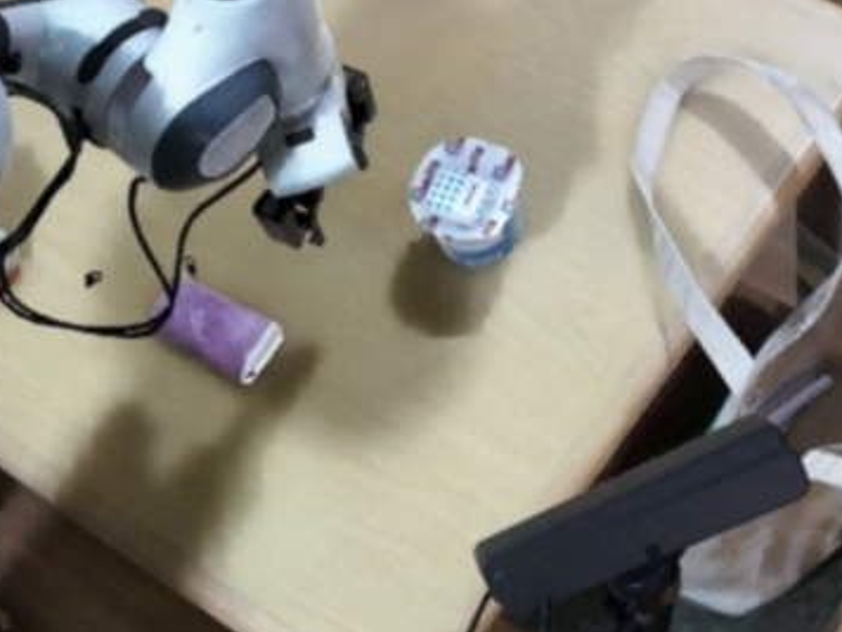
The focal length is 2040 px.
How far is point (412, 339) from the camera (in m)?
1.789
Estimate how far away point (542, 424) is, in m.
1.736
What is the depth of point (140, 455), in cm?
180.2
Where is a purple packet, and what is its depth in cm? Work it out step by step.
Pixel: (202, 323)
Endpoints: (203, 361), (233, 303)
Size in the image = sqrt((233 - 203)^2 + (361 - 303)^2) = 65 px
True size ≈ 5.8 cm
Depth = focal length * true size / size in the image = 2040 * 5.8 / 65 = 182.0 cm
